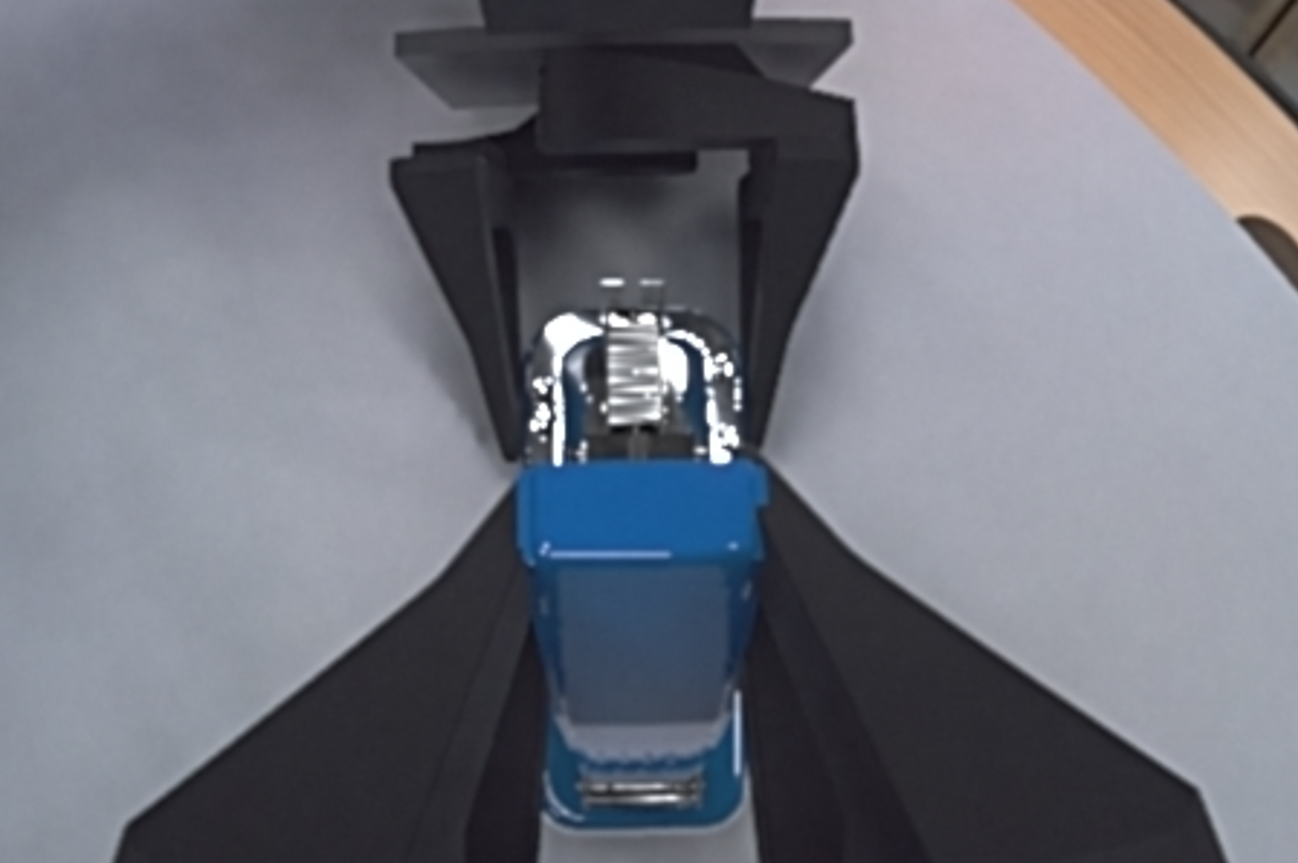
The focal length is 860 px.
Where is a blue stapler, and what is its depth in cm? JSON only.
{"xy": [633, 737], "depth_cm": 11.3}
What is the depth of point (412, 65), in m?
0.19
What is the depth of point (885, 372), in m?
0.23
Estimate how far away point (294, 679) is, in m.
0.20
